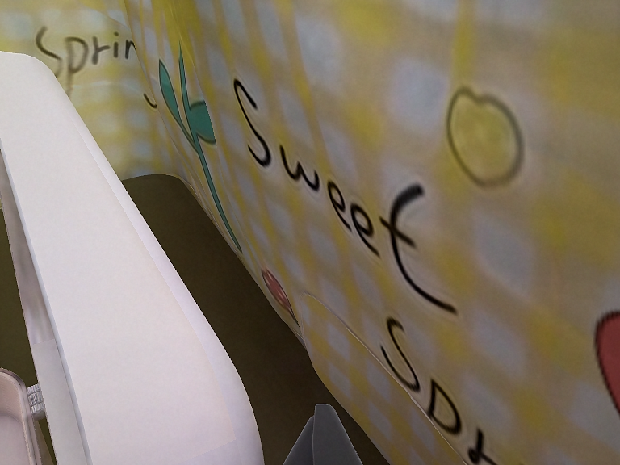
[request] Do you know how far the fingertips are from the point at (577, 212)? [meters] No need to be exact.
[reply] 0.09 metres
[request] Which direction along each gripper axis, and how far, to get the fingertips on the point at (88, 203)? [meters] No need to be exact.
[reply] Left by 0.05 metres / up by 0.04 metres / forward by 0.02 metres
[request] For the fingers to point straight at the point at (411, 215), how much horizontal and vertical travel is needed? [meters] No need to be exact.
[reply] Right by 0.03 metres / up by 0.00 metres
[request] How far ahead of your fingertips is the point at (411, 215), counting only the way the gripper faces? [meters] No need to be exact.
[reply] 0.11 metres
